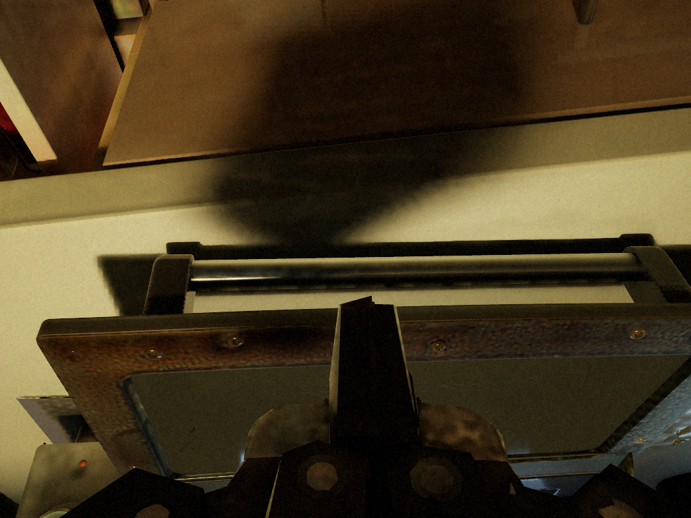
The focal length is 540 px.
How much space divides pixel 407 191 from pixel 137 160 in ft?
0.489

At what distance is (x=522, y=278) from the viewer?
0.284 metres

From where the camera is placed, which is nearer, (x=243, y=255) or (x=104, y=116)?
(x=243, y=255)

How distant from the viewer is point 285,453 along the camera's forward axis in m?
0.065

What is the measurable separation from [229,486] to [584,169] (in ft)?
0.834

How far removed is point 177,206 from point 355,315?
19.4 centimetres

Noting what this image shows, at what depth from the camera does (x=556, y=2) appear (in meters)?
0.384

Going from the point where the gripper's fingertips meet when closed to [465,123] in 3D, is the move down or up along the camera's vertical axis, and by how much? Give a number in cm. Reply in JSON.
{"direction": "up", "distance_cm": 9.2}

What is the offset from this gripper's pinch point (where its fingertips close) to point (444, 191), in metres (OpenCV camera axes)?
(0.046, -0.050, 0.166)

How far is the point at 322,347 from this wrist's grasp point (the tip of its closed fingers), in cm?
14.1

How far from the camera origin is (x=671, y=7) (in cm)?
36.7

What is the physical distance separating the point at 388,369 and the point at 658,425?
337 mm

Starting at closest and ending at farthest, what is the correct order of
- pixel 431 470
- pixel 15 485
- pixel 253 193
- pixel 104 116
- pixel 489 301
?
pixel 431 470 < pixel 253 193 < pixel 489 301 < pixel 104 116 < pixel 15 485

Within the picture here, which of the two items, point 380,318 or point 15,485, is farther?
point 15,485

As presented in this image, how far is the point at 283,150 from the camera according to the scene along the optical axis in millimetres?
300

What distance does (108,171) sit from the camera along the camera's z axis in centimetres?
28.8

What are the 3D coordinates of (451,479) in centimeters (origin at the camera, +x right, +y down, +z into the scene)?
(1.2, 2.5, 6.1)

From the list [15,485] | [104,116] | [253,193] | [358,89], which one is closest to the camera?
[253,193]

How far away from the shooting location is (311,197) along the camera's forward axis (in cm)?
26.9

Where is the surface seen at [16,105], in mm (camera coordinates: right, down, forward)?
(-176, -82, 291)

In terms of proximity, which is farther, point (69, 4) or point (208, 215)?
point (69, 4)

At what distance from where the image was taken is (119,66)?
0.437 m

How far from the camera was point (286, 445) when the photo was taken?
7.3 cm

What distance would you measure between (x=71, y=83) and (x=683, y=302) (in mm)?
376

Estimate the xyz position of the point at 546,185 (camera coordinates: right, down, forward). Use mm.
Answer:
(103, -38, 277)

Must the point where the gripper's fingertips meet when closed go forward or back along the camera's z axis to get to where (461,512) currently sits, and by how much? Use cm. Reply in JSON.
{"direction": "back", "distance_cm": 5.0}
